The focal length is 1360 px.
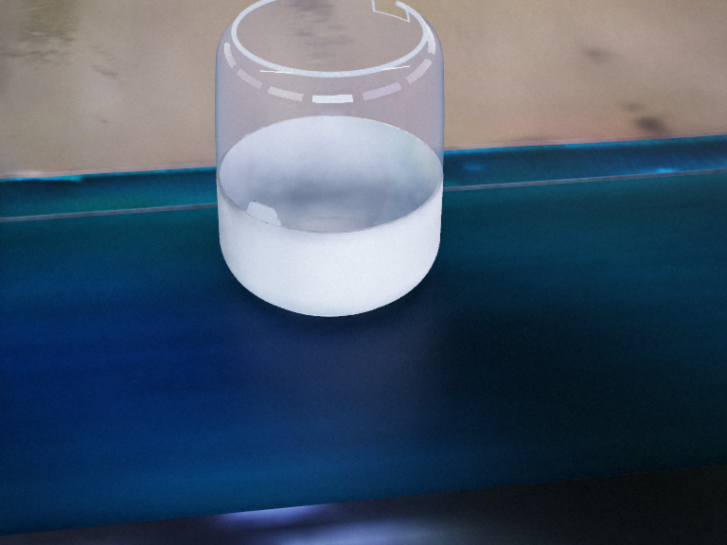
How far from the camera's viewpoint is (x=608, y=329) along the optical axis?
978mm

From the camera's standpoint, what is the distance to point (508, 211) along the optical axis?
110.4cm

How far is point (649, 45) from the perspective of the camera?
133.7 centimetres

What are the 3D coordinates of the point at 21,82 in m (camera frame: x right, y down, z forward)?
(-0.317, -0.176, 1.256)

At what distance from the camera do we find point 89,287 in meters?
1.011

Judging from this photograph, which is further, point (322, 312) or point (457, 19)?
point (457, 19)

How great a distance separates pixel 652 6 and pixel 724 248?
0.435 m

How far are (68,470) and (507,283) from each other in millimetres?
359

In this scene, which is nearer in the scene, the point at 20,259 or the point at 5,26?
the point at 20,259

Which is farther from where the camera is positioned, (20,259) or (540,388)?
(20,259)

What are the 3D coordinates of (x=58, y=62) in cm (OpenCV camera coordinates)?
(-29.0, -20.0, 129.0)

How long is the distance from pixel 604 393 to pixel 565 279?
0.433 feet

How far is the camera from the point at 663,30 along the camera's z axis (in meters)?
1.366

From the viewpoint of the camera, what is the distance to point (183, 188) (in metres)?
1.118

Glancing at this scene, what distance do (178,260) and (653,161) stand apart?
1.376ft

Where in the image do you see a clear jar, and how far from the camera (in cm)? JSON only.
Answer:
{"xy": [298, 235], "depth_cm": 92.5}

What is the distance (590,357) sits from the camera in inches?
37.49

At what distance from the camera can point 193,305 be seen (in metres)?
0.995
